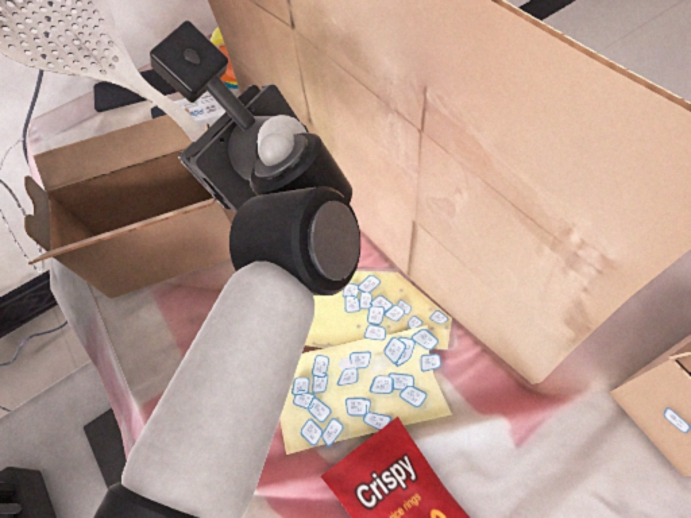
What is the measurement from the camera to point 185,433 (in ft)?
0.652

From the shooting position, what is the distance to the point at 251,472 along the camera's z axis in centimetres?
20.9

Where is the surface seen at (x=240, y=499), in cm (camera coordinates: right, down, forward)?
(-4.7, 10.8, 20.3)

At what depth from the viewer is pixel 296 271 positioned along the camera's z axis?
0.245 meters

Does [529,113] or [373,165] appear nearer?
[529,113]

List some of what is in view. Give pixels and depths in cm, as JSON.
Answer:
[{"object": "yellow sticker sheet", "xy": [408, 382], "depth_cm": 57.7}, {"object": "light grey slotted strainer", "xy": [120, 74], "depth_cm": 47.0}]

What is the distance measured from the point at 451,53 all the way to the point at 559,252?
17.0 cm

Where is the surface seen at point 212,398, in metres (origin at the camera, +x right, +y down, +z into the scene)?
(-0.060, 0.063, 0.207)

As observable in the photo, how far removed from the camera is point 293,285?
24.4 centimetres

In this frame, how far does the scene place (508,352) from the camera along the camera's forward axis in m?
0.562

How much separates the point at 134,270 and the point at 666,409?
2.188ft

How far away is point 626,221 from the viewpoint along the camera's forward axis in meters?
0.282

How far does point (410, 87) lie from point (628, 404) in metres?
0.447

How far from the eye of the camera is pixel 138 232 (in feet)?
1.894

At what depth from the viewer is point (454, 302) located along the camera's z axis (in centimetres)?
58.8

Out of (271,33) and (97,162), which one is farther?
(97,162)

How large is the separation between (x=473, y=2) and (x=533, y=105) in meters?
0.074

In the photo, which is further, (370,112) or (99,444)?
(99,444)
